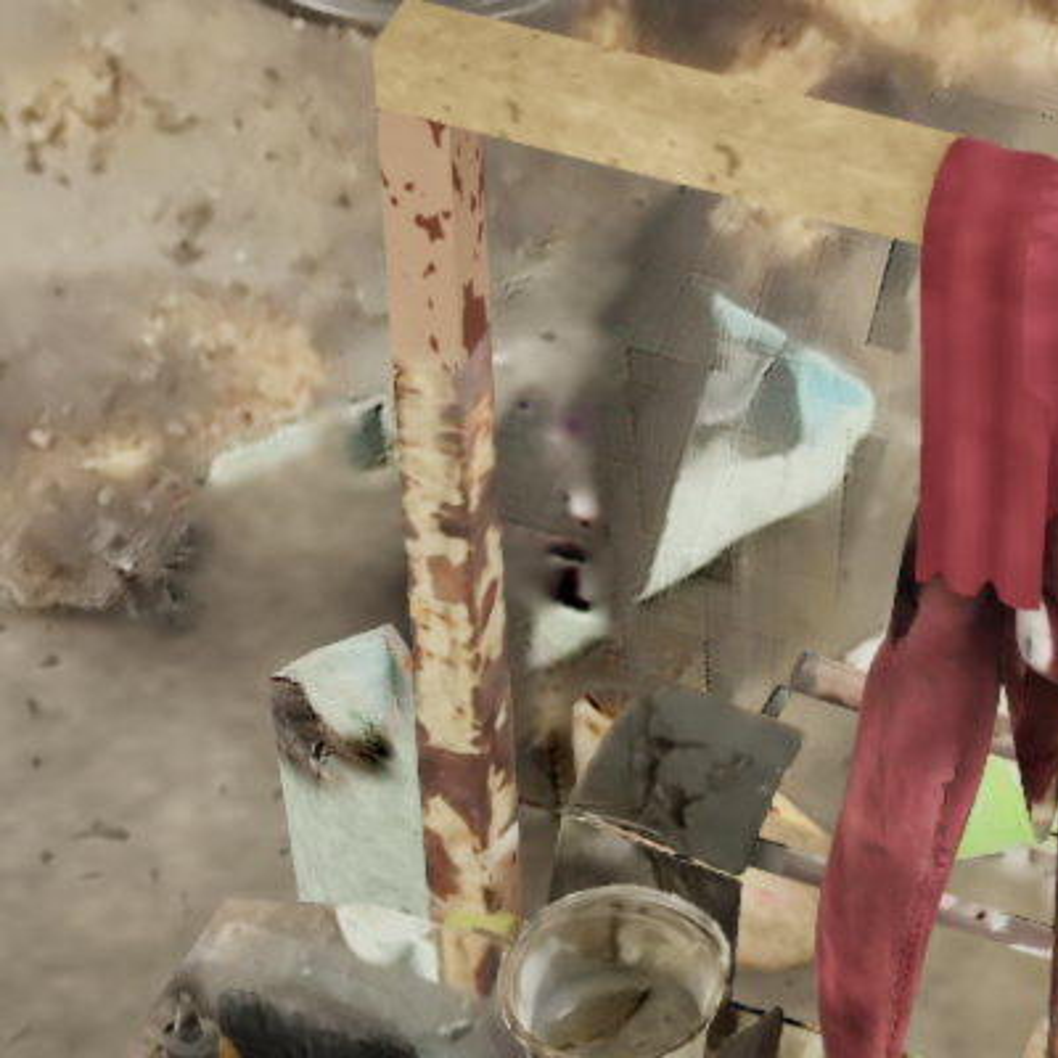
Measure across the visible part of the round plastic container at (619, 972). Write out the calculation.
Physical span ≈ 11.4 cm
Edges: (497, 972), (729, 972)
Span in pixels = 729 - 497 = 232 px
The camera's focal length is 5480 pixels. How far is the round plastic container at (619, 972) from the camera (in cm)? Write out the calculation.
Distance from the camera = focal length * physical span / span in pixels = 5480 * 11.4 / 232 = 269.3 cm
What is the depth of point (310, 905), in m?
2.844
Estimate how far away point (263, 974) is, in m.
2.811
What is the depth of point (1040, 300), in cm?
233.7
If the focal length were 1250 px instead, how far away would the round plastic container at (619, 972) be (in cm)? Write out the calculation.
Distance from the camera = focal length * physical span / span in pixels = 1250 * 11.4 / 232 = 61.4 cm
